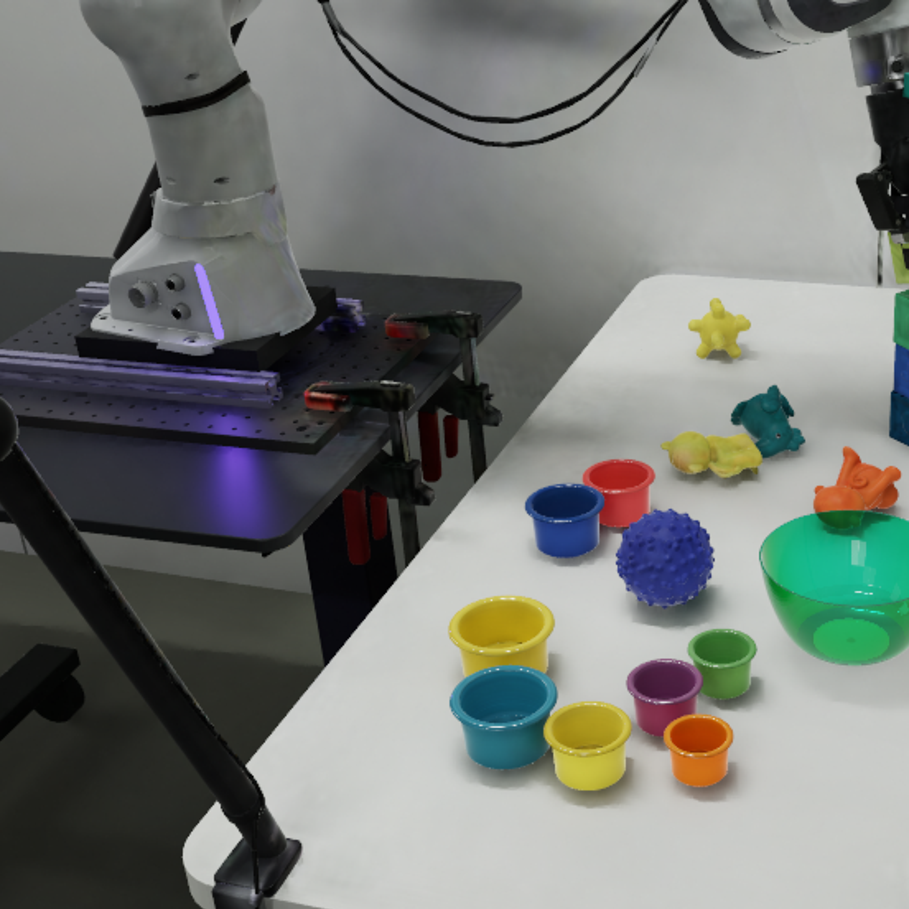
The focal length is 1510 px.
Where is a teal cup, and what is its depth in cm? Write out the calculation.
Position in the image: (516, 718)
Edge pixels: (503, 665), (503, 769)
Size in pixels = 769 - 665 = 104 px
True size: about 8.3 cm
Depth = focal length * true size / size in pixels = 1510 * 8.3 / 104 = 120.5 cm
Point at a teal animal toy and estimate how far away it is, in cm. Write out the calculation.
Position in the image: (774, 425)
Edge pixels: (752, 397), (781, 452)
Size in pixels = sqrt((781 - 752)^2 + (452 - 397)^2) = 62 px
True size: about 6.5 cm
Depth = focal length * true size / size in pixels = 1510 * 6.5 / 62 = 158.3 cm
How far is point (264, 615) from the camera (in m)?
2.48
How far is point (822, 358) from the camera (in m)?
1.78
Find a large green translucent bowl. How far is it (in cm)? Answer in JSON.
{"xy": [839, 616], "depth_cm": 116.3}
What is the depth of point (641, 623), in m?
1.30
